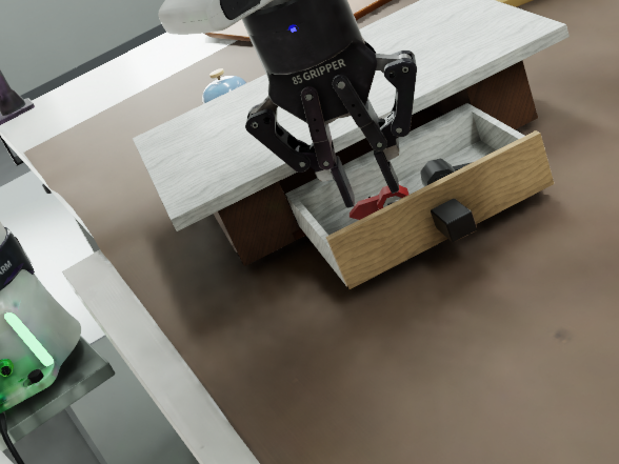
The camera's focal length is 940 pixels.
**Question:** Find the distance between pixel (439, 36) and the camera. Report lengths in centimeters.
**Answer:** 89.2 centimeters.

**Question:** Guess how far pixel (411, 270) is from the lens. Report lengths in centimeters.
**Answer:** 72.8 centimeters.

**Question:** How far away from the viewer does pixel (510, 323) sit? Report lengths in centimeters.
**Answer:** 62.7 centimeters.

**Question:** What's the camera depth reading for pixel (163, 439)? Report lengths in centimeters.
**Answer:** 196.6 centimeters.

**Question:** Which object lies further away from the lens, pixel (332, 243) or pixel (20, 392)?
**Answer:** Pixel (20, 392).

